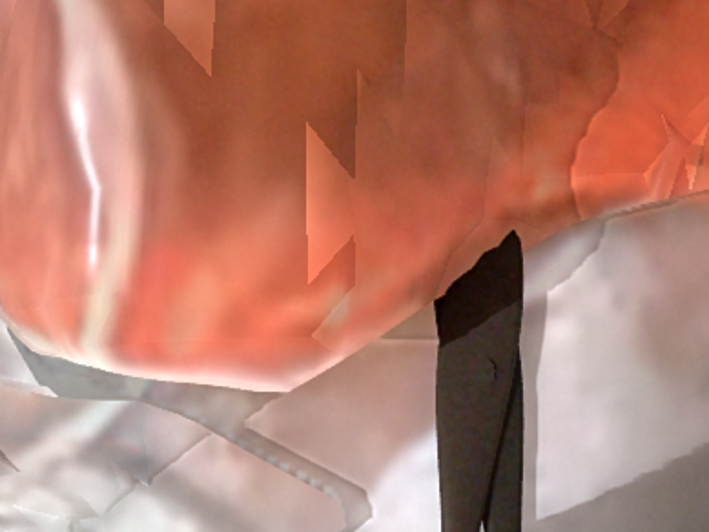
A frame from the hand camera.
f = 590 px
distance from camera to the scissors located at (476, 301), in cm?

About 11.6cm

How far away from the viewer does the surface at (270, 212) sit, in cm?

About 8.1cm

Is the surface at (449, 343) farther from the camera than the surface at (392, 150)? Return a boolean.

True

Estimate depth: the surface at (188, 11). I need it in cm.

About 7.5cm

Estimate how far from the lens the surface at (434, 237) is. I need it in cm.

About 10.5cm

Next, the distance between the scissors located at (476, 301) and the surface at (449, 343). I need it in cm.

About 1.0cm

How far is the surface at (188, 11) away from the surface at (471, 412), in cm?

About 8.5cm

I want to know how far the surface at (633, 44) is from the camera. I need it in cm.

About 11.2cm

